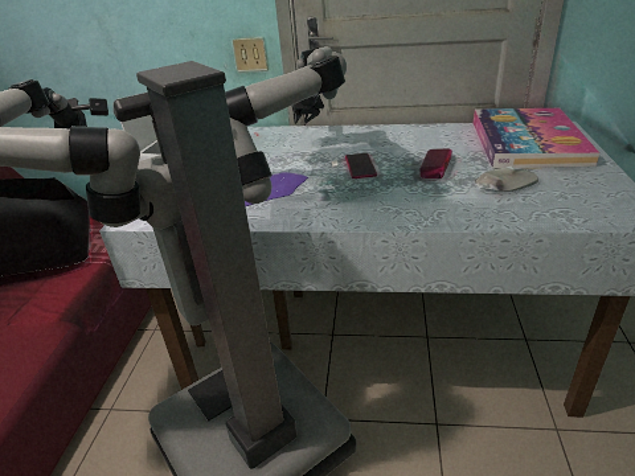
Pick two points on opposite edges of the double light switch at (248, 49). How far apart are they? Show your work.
True size ≈ 10.9 cm
Opposite edges: (247, 38), (251, 69)
Apparent size = √((251 − 247)² + (69 − 38)²) = 31 px
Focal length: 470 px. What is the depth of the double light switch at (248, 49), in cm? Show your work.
Depth = focal length × true size / apparent size = 470 × 10.9 / 31 = 165.3 cm
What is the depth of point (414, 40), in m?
1.660
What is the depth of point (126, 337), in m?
1.872
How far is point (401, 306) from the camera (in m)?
2.073
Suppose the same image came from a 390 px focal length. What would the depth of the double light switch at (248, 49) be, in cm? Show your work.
Depth = focal length × true size / apparent size = 390 × 10.9 / 31 = 137.1 cm
